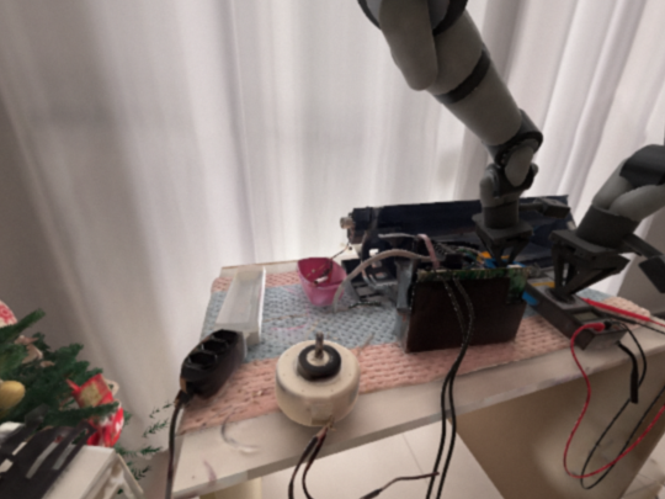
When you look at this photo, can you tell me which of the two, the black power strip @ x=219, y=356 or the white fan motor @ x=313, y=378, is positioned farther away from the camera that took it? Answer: The black power strip
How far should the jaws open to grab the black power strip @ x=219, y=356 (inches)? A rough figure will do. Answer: About 2 in
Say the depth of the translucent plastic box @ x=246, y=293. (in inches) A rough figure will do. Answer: About 18 in
